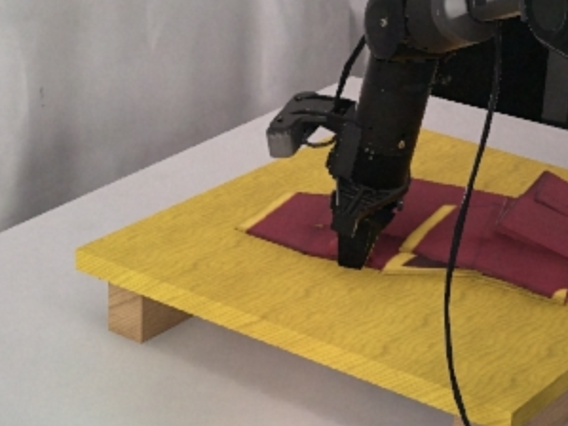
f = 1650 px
> Tell me if pixel [227, 339] is beyond 1 meter from the camera. True or false?
True.
> Please compare pixel [559, 402] and pixel [133, 213] and say which is nearer to the camera.
Pixel [559, 402], by the look of it.
> Camera distance of pixel [259, 42]? Report lengths in m.
2.20 meters from the camera.
> Looking at this photo, is pixel [356, 354] or pixel [293, 213] farther from where the picture was taken?
That's pixel [293, 213].
> At what distance from the camera does pixel [251, 174] appear? Report lengths in m.
1.65 meters, roughly.
> How far would I have to move to get from pixel [559, 402] to pixel [251, 174] in a straight line? Report lengths in m.
Somewhere around 0.44 meters.
